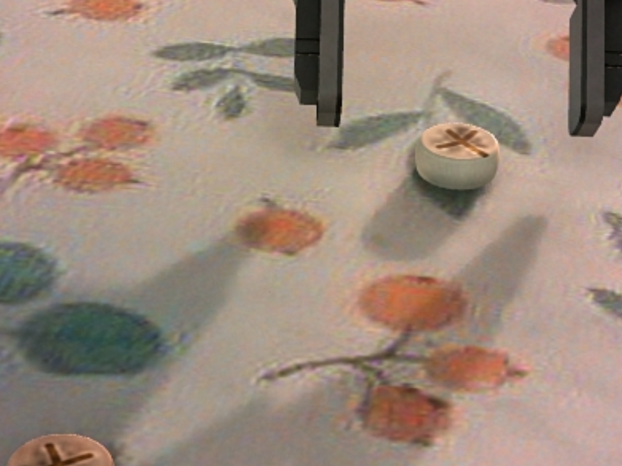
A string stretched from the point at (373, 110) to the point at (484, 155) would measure 5.5 centimetres.
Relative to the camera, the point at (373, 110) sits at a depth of 57.7 centimetres.
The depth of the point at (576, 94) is 53.8 centimetres.
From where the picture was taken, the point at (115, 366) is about 46.0 centimetres away.
